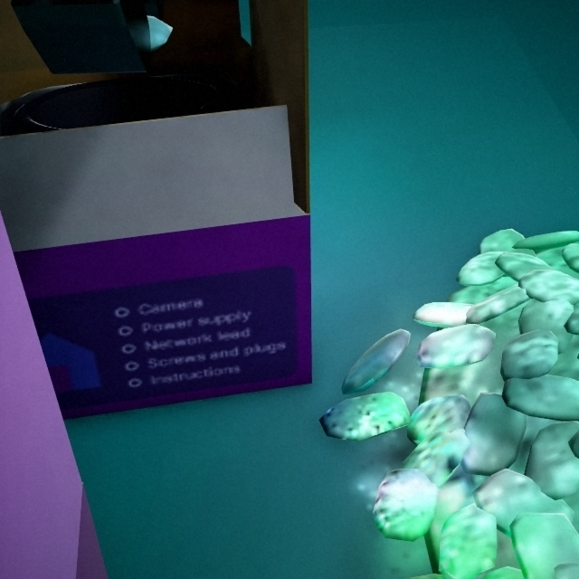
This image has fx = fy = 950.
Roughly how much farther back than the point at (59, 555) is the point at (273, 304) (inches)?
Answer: Depth difference is 7.8 in.
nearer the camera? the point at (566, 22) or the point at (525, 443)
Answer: Looks like the point at (525, 443).
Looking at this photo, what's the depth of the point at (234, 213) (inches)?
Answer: It's 17.3 in away.
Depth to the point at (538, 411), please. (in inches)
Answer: I'd say 17.8 in.
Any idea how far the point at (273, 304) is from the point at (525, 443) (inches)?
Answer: ~5.5 in
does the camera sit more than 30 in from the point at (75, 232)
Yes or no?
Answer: no
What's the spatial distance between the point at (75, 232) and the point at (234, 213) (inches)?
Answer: Approximately 2.9 in.
